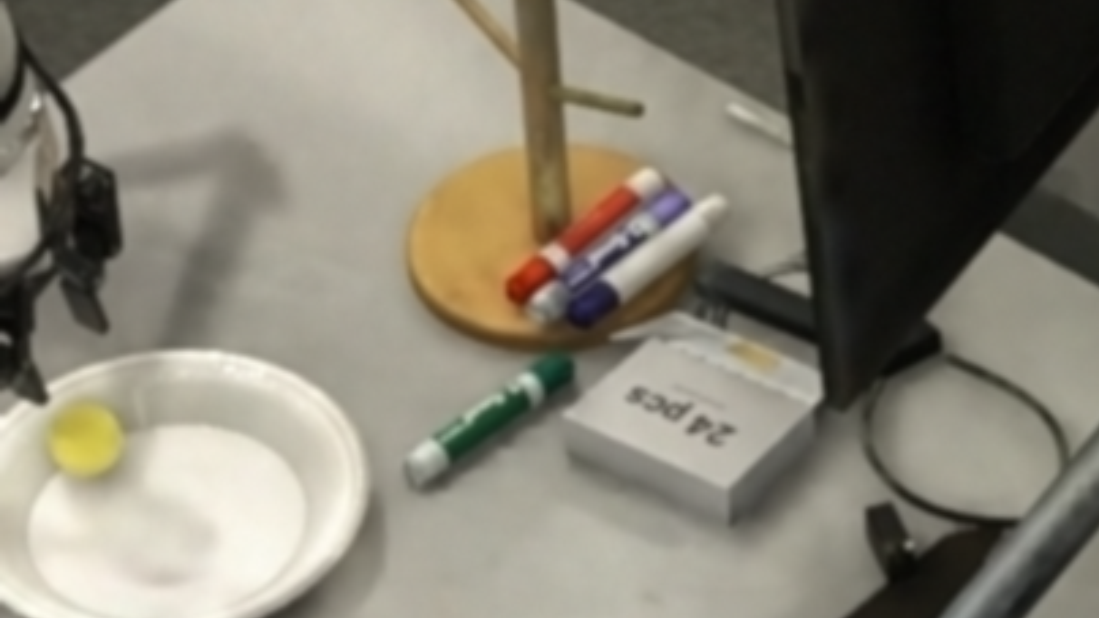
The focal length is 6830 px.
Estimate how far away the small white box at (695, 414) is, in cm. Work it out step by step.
Physical span ≈ 11.7 cm
Endpoints: (608, 375), (799, 461)
Span in the image = √((799 − 608)² + (461 − 375)²) = 209 px
Distance from the camera = focal length × physical span ÷ span in the image = 6830 × 11.7 ÷ 209 = 382.3 cm
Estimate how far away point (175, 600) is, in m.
3.73
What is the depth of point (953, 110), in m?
3.60
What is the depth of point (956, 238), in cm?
365.0
